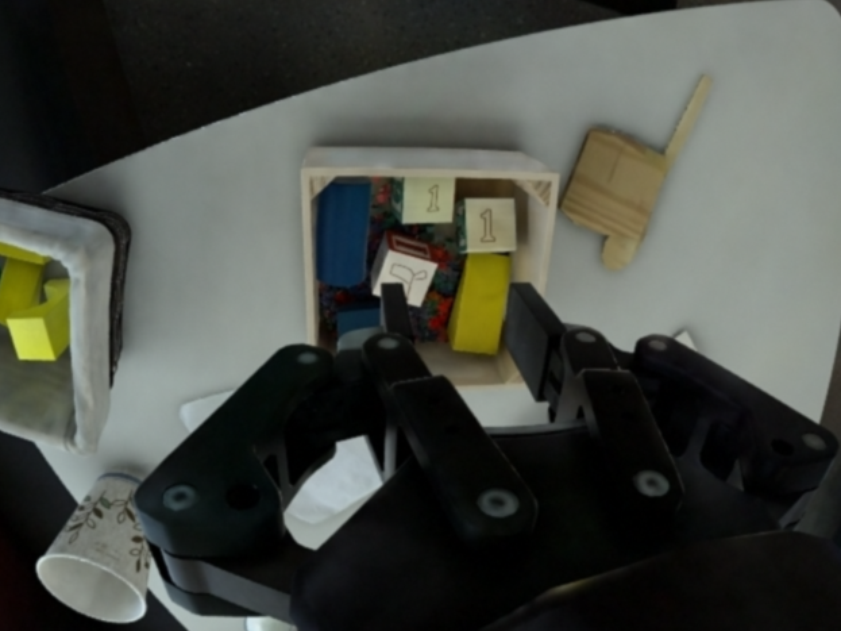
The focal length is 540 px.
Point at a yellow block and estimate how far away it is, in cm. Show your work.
Location: (483, 322)
Opposite edges: (455, 298), (504, 306)
Apparent size = √((504 - 455)² + (306 - 298)²) = 50 px
True size ≈ 3.2 cm
Distance from the camera = focal length × true size / apparent size = 540 × 3.2 / 50 = 34.6 cm
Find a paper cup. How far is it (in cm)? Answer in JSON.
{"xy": [103, 547], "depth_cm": 32.0}
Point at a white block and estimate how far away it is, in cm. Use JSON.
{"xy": [407, 262], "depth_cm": 30.1}
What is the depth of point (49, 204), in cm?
30.7
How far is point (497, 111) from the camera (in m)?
0.307
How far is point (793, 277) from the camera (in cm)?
35.6
